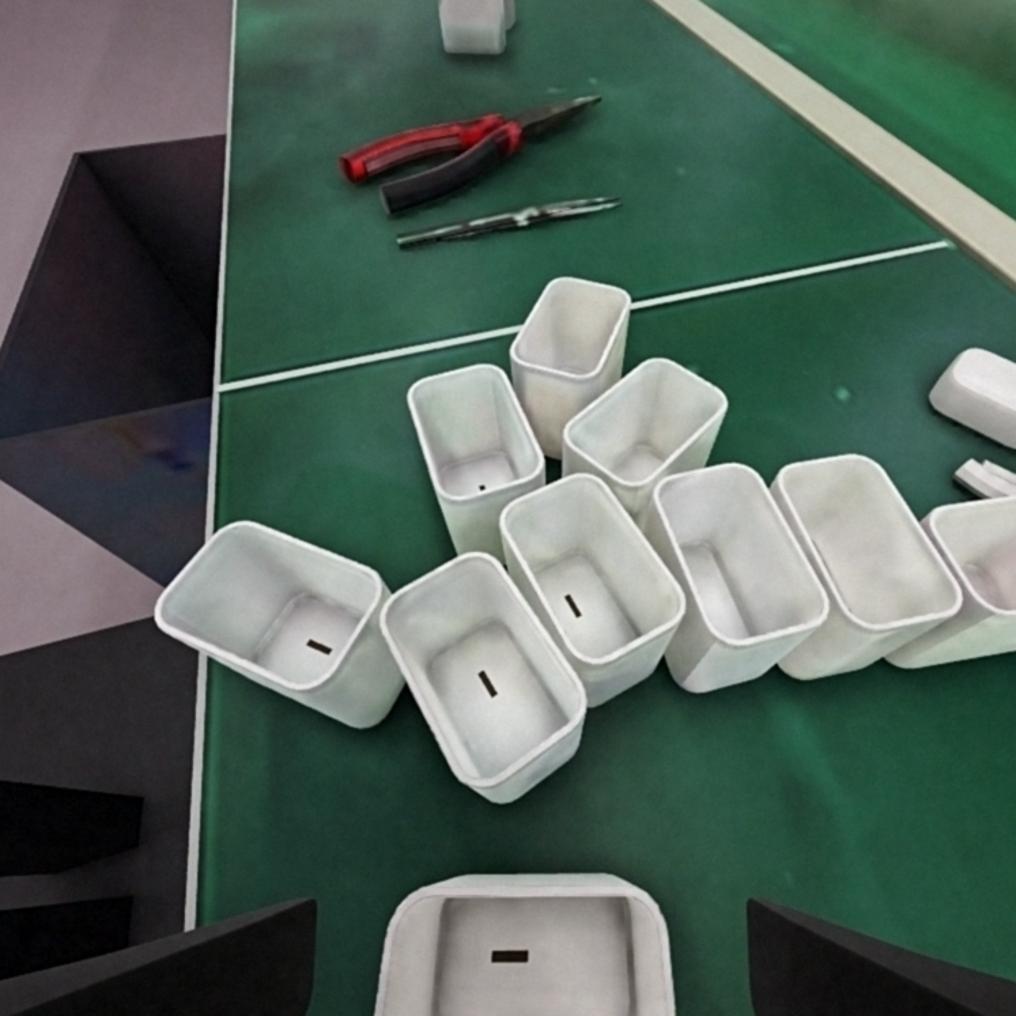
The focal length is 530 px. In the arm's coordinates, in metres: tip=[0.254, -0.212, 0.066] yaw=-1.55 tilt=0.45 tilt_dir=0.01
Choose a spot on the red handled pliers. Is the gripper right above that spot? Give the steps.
Red handled pliers: at (502, 138)
Spot straight below the gripper: (540, 913)
Gap right in the picture ≈ -0.030 m
Gap up in the picture ≈ 0.351 m
Picture right, in the arm's axes = (cos(yaw), sin(yaw)) = (cos(-1.55), sin(-1.55)) = (0.021, -1.000)
Picture up, in the arm's axes = (-sin(yaw), cos(yaw)) = (1.000, 0.021)
Move = gap right * picture right + gap up * picture up = -0.030 * (0.021, -1.000) + 0.351 * (1.000, 0.021) = (0.350, 0.037) m
New position = tip + move = (0.254, -0.212) + (0.350, 0.037) = (0.604, -0.175) m
Distance to move = sqrt(0.350^2 + 0.037^2) = 0.352 m
Lined up (within 0.02 m)? 0.352 >= 0.02, so no
